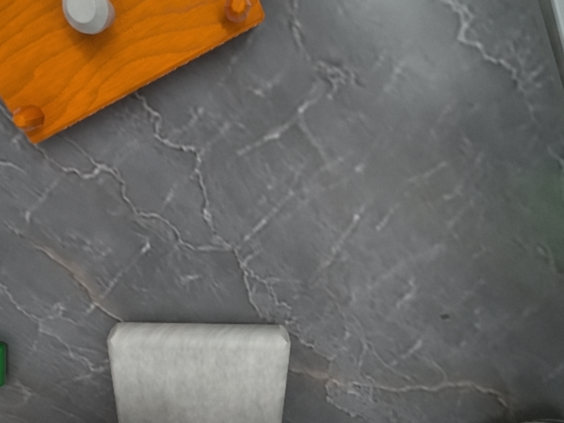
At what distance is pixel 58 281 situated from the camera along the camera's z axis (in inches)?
5.41

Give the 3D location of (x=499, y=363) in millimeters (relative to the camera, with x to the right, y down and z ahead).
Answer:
(93, 67, 183)

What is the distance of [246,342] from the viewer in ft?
0.476

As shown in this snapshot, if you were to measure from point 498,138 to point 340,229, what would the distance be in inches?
2.30

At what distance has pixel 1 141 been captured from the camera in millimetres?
116

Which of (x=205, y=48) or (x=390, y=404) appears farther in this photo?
(x=390, y=404)

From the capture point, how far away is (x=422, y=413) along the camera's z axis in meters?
0.190

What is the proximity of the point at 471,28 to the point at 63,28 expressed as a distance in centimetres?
11.6

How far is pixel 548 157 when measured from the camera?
0.147 metres

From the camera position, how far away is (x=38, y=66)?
9.8 centimetres

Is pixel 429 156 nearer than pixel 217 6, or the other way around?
pixel 217 6

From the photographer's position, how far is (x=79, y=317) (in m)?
0.145

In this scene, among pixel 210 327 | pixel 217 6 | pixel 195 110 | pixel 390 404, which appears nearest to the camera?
pixel 217 6

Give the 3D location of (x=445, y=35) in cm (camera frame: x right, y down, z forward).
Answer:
(4.7, -5.2, 12.7)

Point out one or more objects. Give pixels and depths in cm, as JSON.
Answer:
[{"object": "orange wooden stand", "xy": [86, 2], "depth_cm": 8.1}, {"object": "pillow", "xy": [208, 406], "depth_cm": 15.3}]

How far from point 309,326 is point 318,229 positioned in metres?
0.044

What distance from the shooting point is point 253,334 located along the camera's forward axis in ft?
0.482

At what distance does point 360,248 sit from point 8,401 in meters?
0.172
